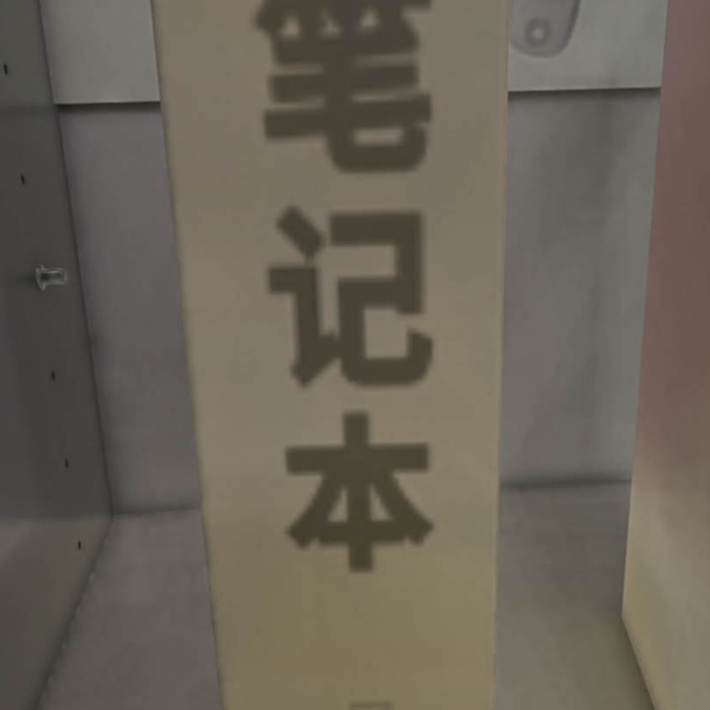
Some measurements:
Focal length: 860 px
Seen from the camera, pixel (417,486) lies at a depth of 87 mm.
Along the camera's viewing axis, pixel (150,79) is 307 mm out.
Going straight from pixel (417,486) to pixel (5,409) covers 179 mm.
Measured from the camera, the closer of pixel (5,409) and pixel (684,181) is pixel (684,181).
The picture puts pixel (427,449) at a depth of 86 mm.
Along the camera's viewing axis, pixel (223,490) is 87 mm out.
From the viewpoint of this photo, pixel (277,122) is 77 mm away.
